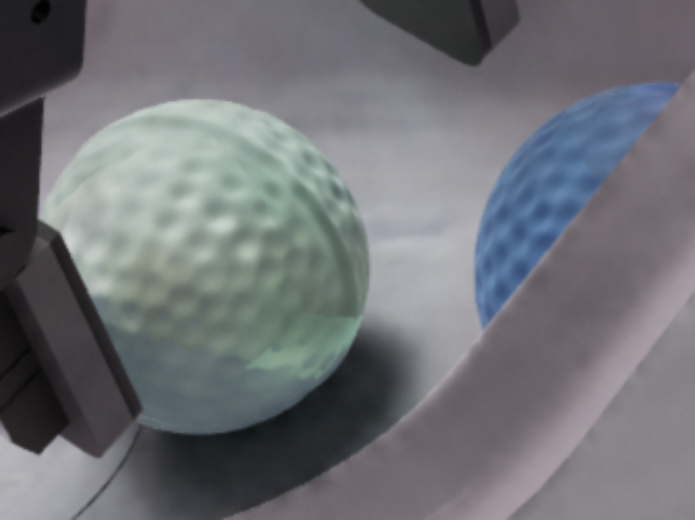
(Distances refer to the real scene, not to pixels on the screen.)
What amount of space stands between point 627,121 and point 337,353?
0.060 meters

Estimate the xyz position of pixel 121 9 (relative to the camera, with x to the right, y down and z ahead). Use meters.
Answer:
(-0.031, -0.034, 0.486)

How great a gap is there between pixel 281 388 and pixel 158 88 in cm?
8.2

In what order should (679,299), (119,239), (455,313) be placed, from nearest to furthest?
(679,299) < (119,239) < (455,313)

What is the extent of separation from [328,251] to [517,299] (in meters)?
0.110

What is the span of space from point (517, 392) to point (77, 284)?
8.7 centimetres

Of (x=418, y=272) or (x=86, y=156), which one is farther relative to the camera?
(x=418, y=272)

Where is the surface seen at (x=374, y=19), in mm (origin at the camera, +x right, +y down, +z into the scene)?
(3, -31, 461)

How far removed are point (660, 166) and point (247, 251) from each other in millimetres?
101

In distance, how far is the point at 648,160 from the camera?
0.319m

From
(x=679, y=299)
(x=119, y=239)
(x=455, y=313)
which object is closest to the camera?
(x=679, y=299)

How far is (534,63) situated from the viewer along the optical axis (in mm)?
449

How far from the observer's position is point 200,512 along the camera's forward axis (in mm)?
421

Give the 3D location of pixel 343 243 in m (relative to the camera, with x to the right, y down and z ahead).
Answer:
(0.000, -0.002, 0.419)

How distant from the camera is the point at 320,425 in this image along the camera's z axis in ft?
1.404

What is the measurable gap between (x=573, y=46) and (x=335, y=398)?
0.054 meters

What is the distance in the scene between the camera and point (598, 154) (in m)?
0.376

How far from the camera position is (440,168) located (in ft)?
1.510

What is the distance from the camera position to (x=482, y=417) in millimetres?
294

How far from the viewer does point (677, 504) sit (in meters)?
0.280

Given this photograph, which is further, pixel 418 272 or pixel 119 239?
pixel 418 272

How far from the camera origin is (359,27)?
46.3cm
